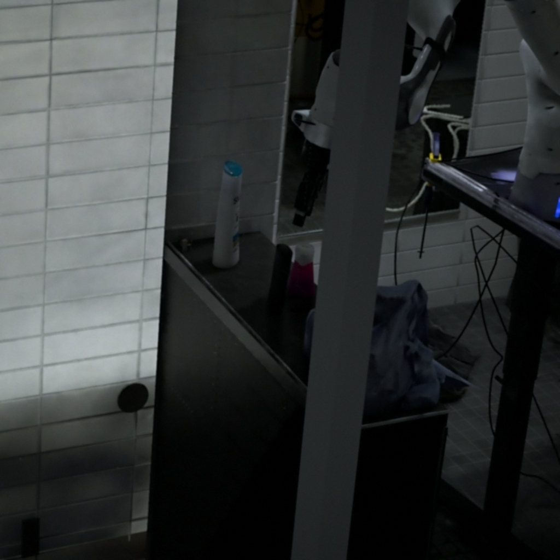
Of point (x=490, y=507) and the pink bottle at (x=307, y=273), the camera is farther from point (x=490, y=507).
The white shampoo bottle at (x=228, y=219) is at a depth of 3.9 m.
As for the dark green black bottle at (x=280, y=261) and point (x=286, y=175), the farther away is point (x=286, y=175).
Point (x=264, y=500) appears at a camera distance of 3.7 m.
The z-distance from the camera to point (x=436, y=4) is 3.7 m.
The vector from the dark green black bottle at (x=280, y=261) to point (x=289, y=526) has a length of 0.5 m.
Point (x=289, y=526) appears at a camera distance of 3.7 m.
From where the picture was taken, point (x=162, y=198) is about 4.1 m away.
